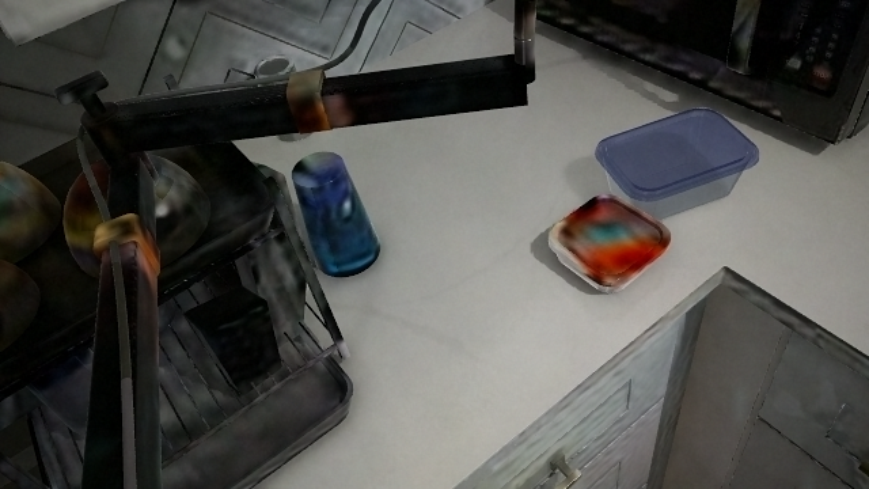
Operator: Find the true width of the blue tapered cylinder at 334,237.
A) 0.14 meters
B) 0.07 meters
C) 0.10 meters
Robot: B
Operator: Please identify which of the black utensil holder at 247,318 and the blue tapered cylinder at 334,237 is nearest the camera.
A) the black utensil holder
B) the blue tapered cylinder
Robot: A
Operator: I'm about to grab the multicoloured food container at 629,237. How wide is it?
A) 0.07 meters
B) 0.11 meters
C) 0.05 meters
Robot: B
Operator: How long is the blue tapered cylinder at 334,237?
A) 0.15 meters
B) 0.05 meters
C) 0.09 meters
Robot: A
